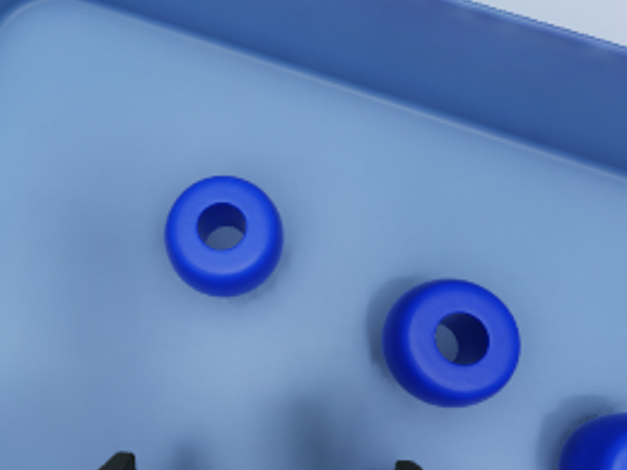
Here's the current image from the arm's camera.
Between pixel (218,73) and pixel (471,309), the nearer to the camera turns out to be pixel (471,309).
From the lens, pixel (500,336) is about 13.5 centimetres away.
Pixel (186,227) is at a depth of 13.5 centimetres.
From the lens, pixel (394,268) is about 15.9 centimetres away.
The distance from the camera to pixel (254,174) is 16.2 centimetres.
